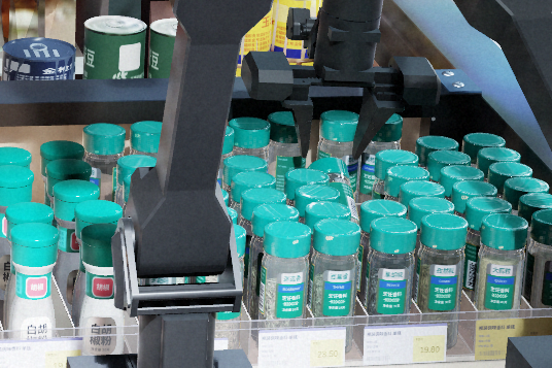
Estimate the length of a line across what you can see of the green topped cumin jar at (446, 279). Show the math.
Actual size ~ 4.2 cm
Endpoints: (416, 276), (463, 281)
Size in pixels = sqrt((463 - 416)**2 + (281 - 276)**2) = 47 px
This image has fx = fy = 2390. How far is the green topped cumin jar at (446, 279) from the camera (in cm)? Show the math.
Depth = focal length * actual size / size in pixels = 2390 * 4.2 / 47 = 213.6 cm
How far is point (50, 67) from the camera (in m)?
2.670
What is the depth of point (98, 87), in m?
2.375
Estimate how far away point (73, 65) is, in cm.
269.7
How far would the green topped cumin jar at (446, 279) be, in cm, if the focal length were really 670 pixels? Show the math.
Depth = focal length * actual size / size in pixels = 670 * 4.2 / 47 = 59.9 cm
